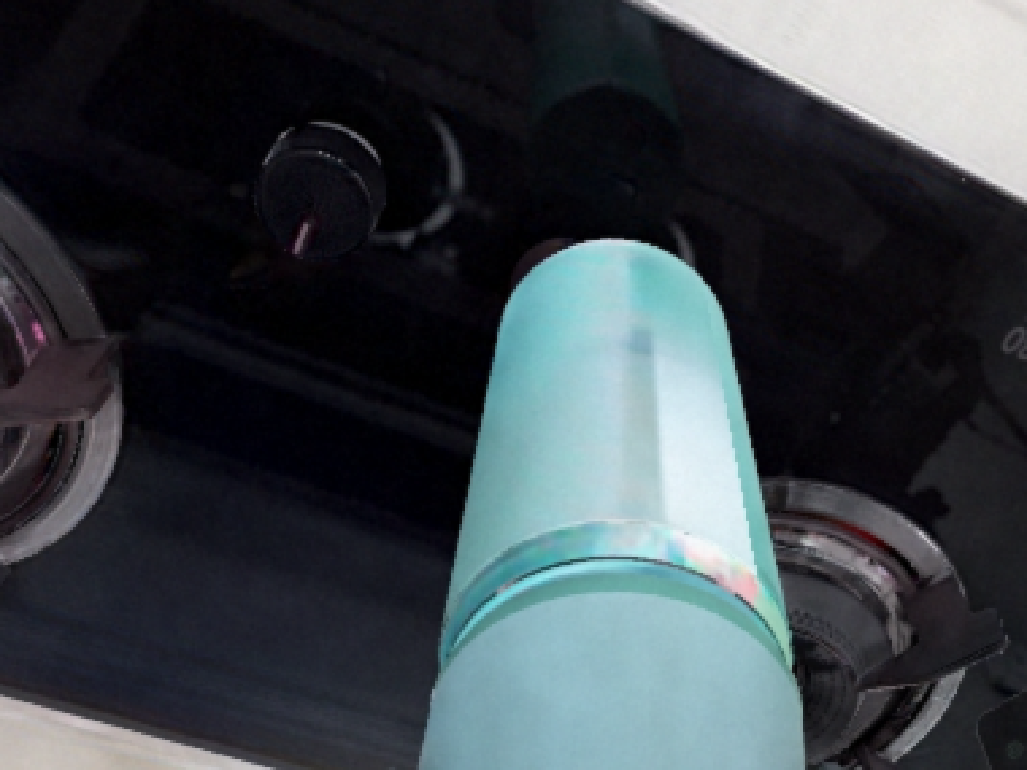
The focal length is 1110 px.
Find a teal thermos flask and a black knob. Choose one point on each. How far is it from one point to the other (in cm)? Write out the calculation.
Teal thermos flask: pixel (606, 398), depth ≈ 23.4 cm
Black knob: pixel (341, 193), depth ≈ 35.9 cm
Difference in the image plane ≈ 12.0 cm
Depth difference = 35.9 − 23.4 = 12.5 cm
Straight-line distance = √(difference in the image plane² + depth difference²) = √(12.0² + 12.5²) = 17.3 cm
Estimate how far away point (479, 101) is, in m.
0.381
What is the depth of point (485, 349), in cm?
43.7
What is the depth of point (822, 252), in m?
0.418
